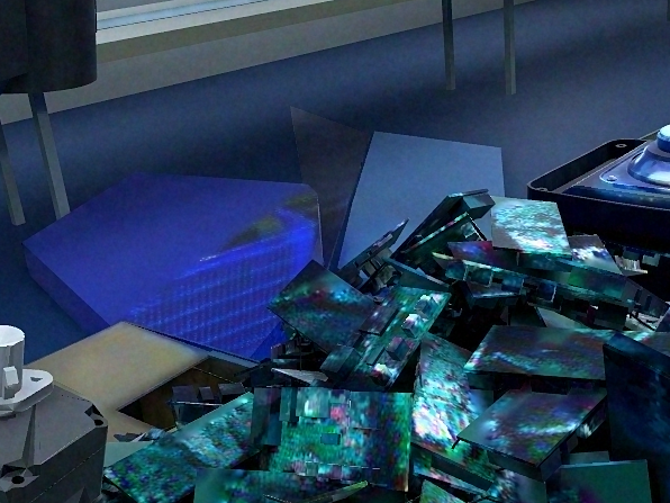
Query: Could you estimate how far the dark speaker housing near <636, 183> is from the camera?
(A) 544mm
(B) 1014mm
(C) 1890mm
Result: A
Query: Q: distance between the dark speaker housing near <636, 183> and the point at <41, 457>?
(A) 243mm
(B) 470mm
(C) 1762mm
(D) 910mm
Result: B
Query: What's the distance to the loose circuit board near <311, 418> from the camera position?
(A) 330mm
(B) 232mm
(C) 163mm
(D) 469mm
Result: A
